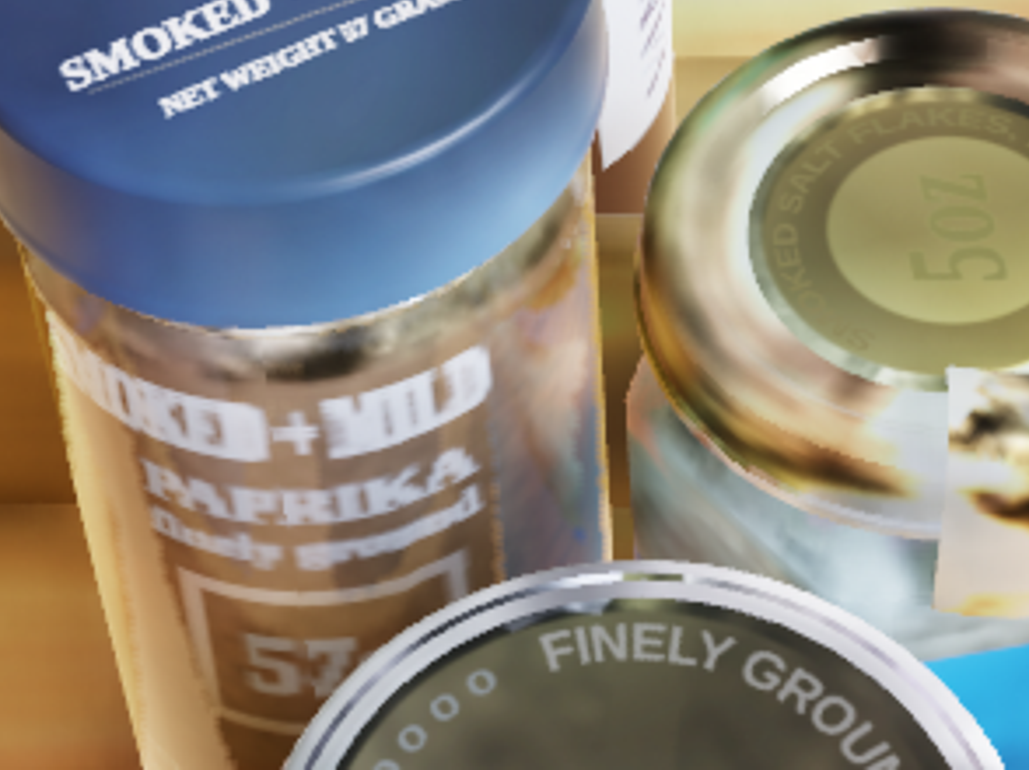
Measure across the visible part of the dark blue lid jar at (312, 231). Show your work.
Physical size: about 4.6 cm
Edges: (31, 310), (591, 154)
Apparent size = sqrt((591 - 31)^2 + (310 - 154)^2) = 581 px
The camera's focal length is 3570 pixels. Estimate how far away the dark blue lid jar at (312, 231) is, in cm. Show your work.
Depth = focal length * physical size / apparent size = 3570 * 4.6 / 581 = 28.3 cm
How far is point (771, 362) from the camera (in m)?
0.277
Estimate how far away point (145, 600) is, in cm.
30.0
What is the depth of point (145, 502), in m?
0.287
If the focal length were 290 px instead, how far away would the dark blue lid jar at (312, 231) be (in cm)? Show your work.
Depth = focal length * physical size / apparent size = 290 * 4.6 / 581 = 2.3 cm
